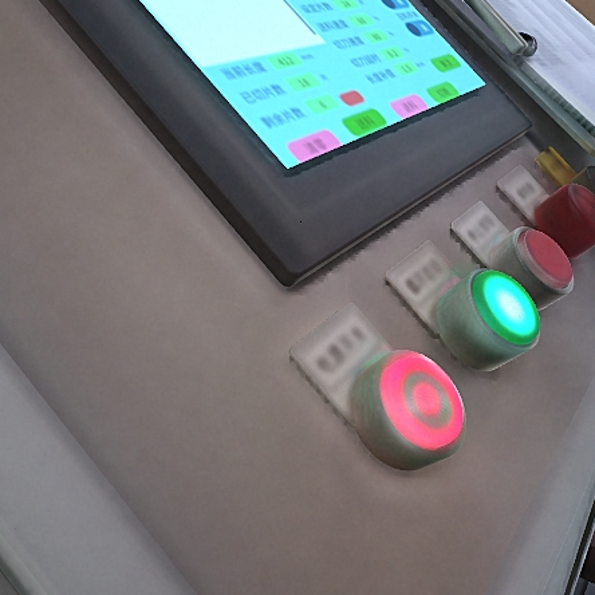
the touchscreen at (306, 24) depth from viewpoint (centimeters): 21.7
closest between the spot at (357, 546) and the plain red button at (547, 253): spot at (357, 546)
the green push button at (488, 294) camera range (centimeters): 16.7
